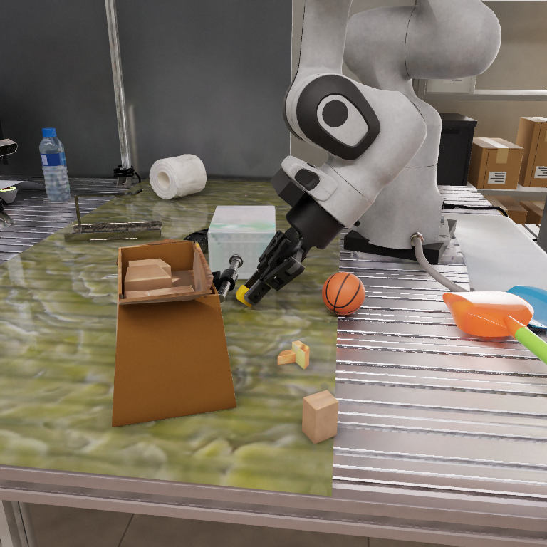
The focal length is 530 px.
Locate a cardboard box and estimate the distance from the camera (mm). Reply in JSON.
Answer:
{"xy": [173, 373], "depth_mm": 527}

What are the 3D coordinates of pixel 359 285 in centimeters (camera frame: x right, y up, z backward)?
(12.1, -1.7, -74.5)

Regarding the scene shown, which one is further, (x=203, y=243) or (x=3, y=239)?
(x=3, y=239)

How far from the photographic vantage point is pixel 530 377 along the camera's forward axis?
0.62 meters

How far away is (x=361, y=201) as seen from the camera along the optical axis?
2.336 feet

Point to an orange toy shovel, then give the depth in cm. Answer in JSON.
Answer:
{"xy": [508, 313], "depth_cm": 67.2}

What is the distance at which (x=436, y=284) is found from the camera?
87.7 cm

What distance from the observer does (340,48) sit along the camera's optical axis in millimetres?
751

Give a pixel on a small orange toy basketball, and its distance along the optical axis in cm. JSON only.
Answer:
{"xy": [347, 293], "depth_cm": 73.4}

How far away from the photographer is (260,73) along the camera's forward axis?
4.816 ft

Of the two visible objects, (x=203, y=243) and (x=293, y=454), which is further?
(x=203, y=243)

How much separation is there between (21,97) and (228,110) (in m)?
0.62

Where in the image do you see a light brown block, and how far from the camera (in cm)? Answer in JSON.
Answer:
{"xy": [318, 405], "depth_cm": 50.1}

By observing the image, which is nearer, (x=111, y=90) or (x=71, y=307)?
(x=71, y=307)

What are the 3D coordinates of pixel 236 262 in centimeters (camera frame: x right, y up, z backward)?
(-6.0, 1.8, -84.9)

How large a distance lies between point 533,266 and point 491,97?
1.63 m

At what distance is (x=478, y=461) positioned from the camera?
49.5cm

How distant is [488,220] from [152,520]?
1.11m

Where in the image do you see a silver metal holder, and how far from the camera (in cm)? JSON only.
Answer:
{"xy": [148, 231], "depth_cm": 107.8}

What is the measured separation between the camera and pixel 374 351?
67.6 centimetres

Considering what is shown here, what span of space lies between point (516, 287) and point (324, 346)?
1.105ft

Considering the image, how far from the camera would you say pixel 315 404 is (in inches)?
19.80

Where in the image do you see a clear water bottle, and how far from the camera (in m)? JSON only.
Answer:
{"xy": [51, 155], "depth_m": 1.304}
